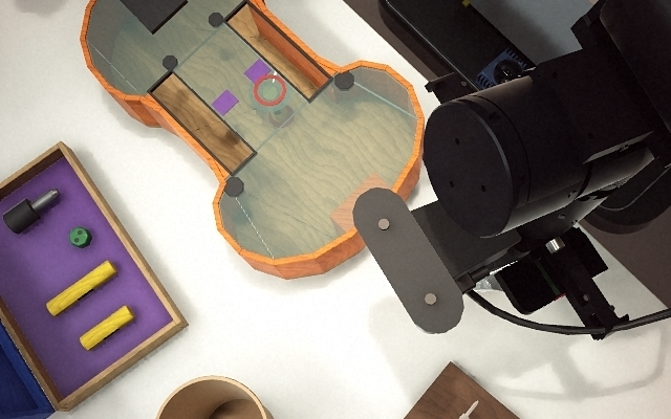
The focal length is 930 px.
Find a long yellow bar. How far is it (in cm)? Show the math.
Pixel: (76, 294)
Edge pixels: (49, 311), (114, 265)
Apparent size = √((114 - 49)² + (311 - 265)²) = 80 px
Actual size ≈ 5.5 cm
Depth = focal length · actual size / apparent size = 930 · 5.5 / 80 = 63.9 cm
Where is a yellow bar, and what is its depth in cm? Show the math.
Pixel: (105, 328)
Edge pixels: (82, 345), (131, 310)
Apparent size = √((131 - 82)² + (345 - 310)²) = 60 px
Actual size ≈ 4.1 cm
Depth = focal length · actual size / apparent size = 930 · 4.1 / 60 = 63.5 cm
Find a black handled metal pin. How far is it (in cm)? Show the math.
Pixel: (16, 218)
Edge pixels: (7, 226), (58, 190)
Apparent size = √((58 - 7)² + (226 - 190)²) = 62 px
Actual size ≈ 4.4 cm
Depth = focal length · actual size / apparent size = 930 · 4.4 / 62 = 66.0 cm
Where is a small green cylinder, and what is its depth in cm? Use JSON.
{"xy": [83, 239], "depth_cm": 66.5}
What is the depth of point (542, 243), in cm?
49.6
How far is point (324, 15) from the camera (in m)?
0.706
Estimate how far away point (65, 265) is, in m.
0.671
